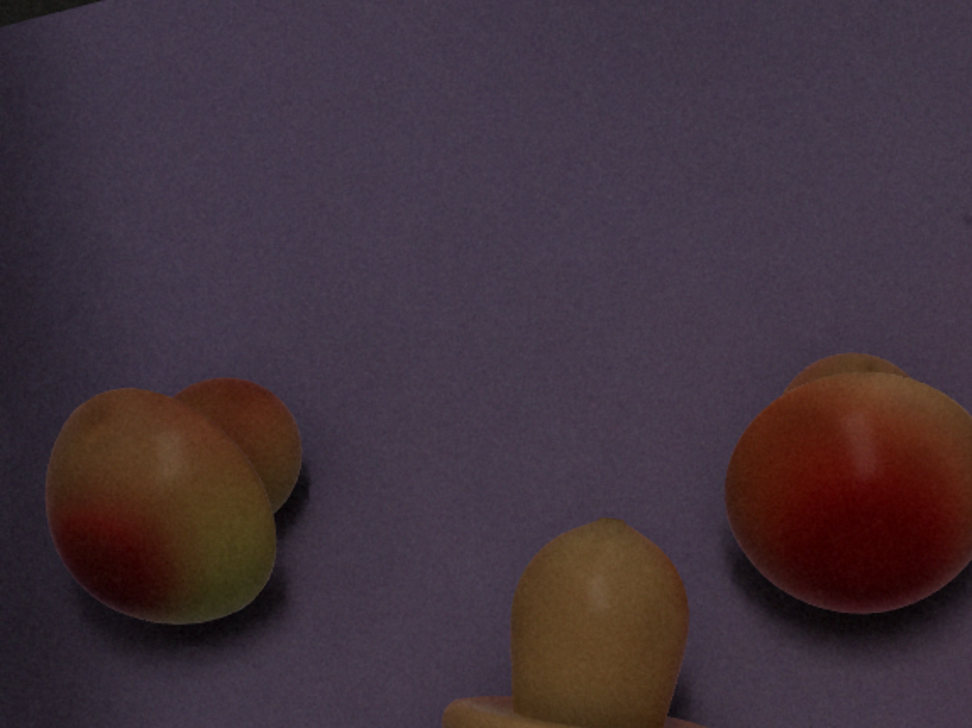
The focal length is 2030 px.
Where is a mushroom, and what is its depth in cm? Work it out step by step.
Pixel: (818, 488)
Edges: (770, 581), (952, 399)
Apparent size = √((952 − 770)² + (581 − 399)²) = 257 px
True size ≈ 6.4 cm
Distance from the camera = focal length × true size / apparent size = 2030 × 6.4 / 257 = 50.6 cm
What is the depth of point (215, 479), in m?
0.51
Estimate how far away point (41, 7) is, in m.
1.89
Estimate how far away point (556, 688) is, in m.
0.46
